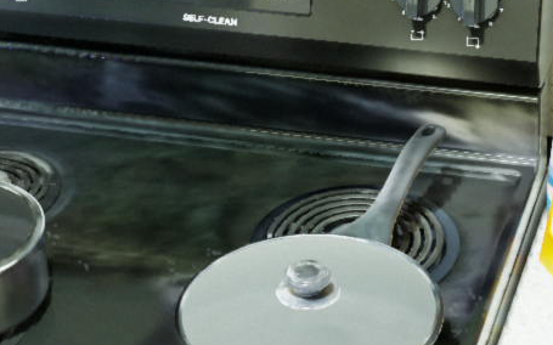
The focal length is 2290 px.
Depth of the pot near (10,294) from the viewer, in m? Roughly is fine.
2.3
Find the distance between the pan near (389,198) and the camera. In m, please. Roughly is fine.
2.4
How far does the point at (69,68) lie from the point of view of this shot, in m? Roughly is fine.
2.7
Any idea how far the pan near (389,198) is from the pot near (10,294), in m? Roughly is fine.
0.4
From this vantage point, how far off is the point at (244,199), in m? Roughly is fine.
2.6
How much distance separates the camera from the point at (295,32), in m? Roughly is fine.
2.6
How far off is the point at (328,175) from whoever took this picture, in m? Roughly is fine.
2.6
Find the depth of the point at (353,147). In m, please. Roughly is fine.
2.6
